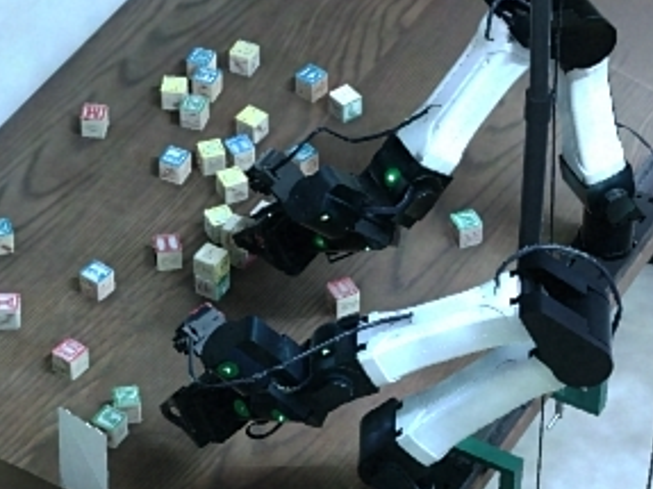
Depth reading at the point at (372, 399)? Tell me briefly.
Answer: The distance between the lens and the point at (372, 399) is 332 centimeters.
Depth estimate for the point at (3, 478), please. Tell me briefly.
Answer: The point at (3, 478) has a depth from the camera of 245 centimeters.
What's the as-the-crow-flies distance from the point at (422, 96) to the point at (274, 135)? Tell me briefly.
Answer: Taking depth into account, the point at (422, 96) and the point at (274, 135) are 20 centimeters apart.
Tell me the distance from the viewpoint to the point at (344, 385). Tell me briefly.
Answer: The point at (344, 385) lies at roughly 294 centimeters from the camera.
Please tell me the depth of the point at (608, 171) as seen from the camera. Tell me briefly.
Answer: In camera coordinates, the point at (608, 171) has a depth of 333 centimeters.
